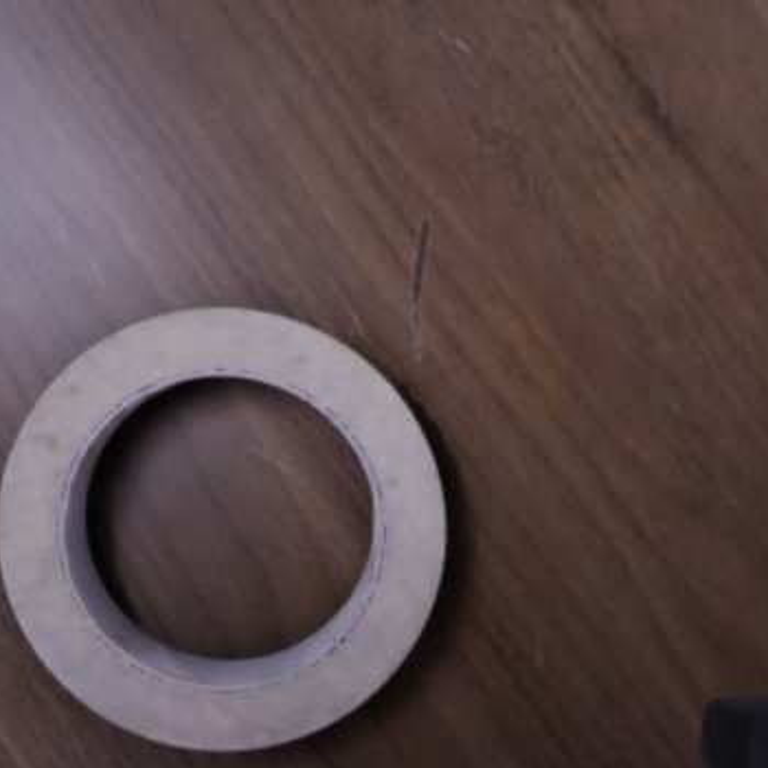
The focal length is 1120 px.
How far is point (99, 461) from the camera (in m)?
0.31
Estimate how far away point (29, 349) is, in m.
0.30
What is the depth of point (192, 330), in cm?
27.9
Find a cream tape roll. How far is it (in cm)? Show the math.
Position in the image: (172, 685)
Edges: (221, 307), (221, 749)
Apparent span = 749 - 307 = 442 px
Physical span ≈ 11.3 cm
Distance from the camera = focal length · physical span / apparent span = 1120 · 11.3 / 442 = 28.6 cm
